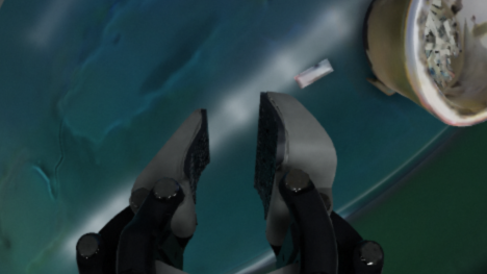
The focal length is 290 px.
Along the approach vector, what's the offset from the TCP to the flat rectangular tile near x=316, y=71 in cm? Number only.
9.9
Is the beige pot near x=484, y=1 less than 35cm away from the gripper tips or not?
Yes
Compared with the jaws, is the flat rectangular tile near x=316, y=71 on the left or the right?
right
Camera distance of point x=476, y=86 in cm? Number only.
16.4
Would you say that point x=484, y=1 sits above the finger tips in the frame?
Yes
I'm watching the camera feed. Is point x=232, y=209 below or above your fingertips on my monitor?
Below
